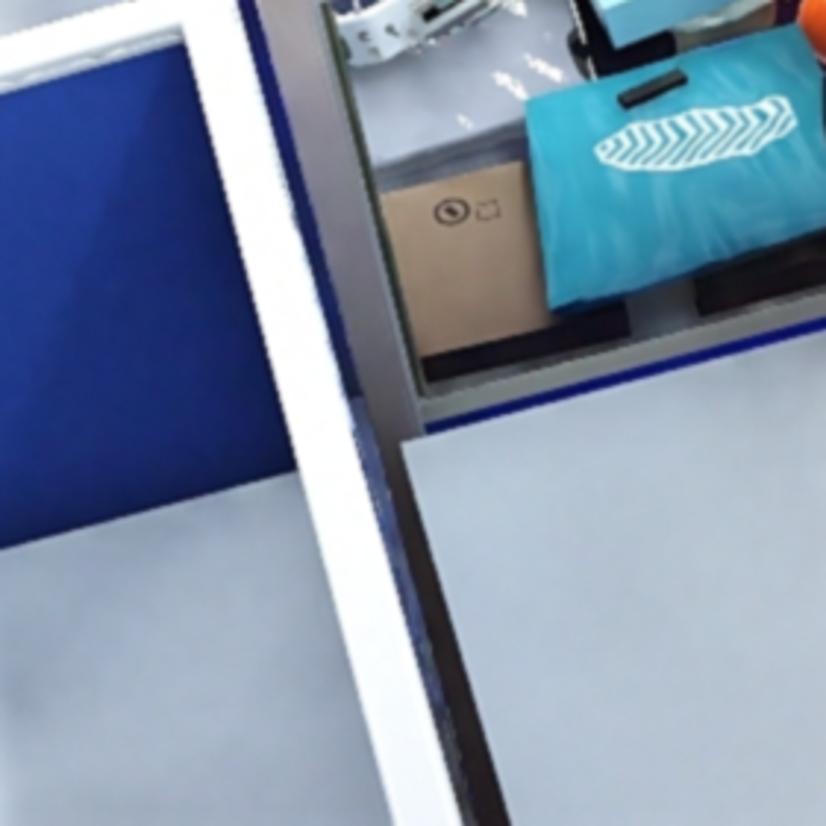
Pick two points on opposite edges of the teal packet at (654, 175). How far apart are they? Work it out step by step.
Real span ≈ 20.7 cm
Endpoints: (538, 210), (822, 126)
Span in pixels = √((822 - 538)² + (210 - 126)²) = 296 px
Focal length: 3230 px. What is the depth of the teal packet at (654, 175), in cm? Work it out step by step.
Depth = focal length · real span / span in pixels = 3230 · 20.7 / 296 = 225.9 cm
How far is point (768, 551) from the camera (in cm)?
213.4
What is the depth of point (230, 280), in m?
2.136
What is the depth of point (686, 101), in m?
2.320
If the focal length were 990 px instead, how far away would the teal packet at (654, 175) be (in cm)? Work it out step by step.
Depth = focal length · real span / span in pixels = 990 · 20.7 / 296 = 69.2 cm
